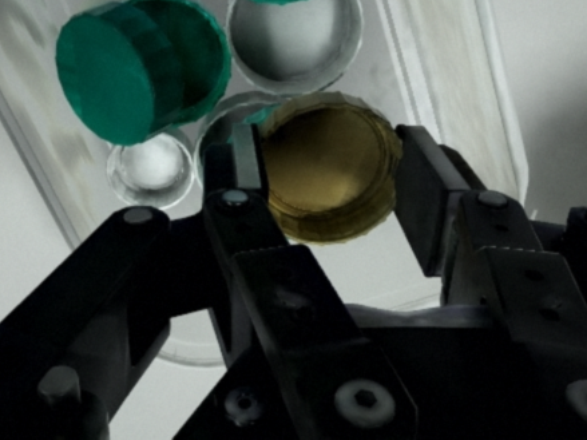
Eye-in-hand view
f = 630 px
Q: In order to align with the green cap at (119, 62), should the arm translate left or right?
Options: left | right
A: left
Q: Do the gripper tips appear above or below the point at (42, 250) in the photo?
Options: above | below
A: above
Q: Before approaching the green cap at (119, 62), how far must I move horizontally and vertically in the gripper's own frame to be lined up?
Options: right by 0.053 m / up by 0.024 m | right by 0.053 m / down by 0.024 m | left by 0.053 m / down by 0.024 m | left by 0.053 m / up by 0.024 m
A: left by 0.053 m / up by 0.024 m
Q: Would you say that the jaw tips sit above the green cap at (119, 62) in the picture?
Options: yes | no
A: no
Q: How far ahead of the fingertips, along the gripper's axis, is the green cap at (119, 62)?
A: 0.012 m
